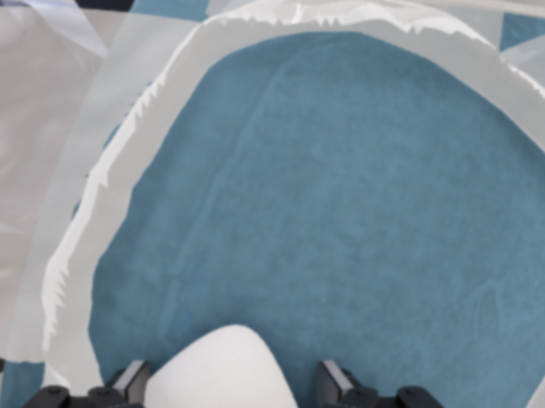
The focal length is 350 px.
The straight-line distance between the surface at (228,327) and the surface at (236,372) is 23 millimetres.
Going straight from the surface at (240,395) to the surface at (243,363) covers 14 millimetres.
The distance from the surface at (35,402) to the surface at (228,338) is 85 millimetres.
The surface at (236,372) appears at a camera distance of 138 millimetres.
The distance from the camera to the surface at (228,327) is 155 millimetres.
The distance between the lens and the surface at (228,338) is 148 millimetres.
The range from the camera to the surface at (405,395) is 113 millimetres.
